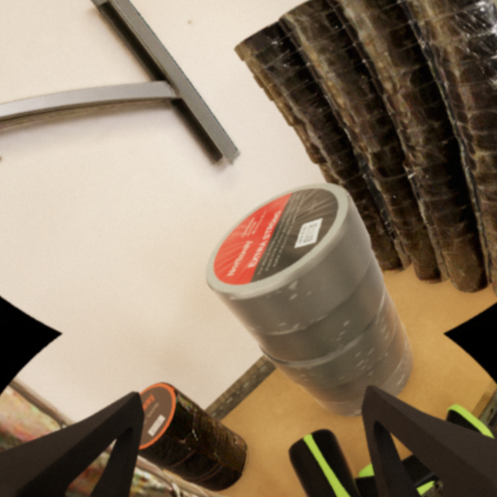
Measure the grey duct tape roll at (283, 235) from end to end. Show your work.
Actual size: about 13.1 cm
Endpoints: (224, 305), (359, 215)
Size in the image = sqrt((359 - 224)^2 + (305 - 215)^2) = 162 px
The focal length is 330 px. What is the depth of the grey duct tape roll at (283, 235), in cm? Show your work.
Distance = focal length * actual size / size in the image = 330 * 13.1 / 162 = 26.7 cm
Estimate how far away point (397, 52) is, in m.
0.226
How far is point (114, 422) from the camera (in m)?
0.092
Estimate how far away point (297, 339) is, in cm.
27.2
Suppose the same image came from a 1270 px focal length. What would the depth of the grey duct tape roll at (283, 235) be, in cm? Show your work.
Distance = focal length * actual size / size in the image = 1270 * 13.1 / 162 = 102.7 cm
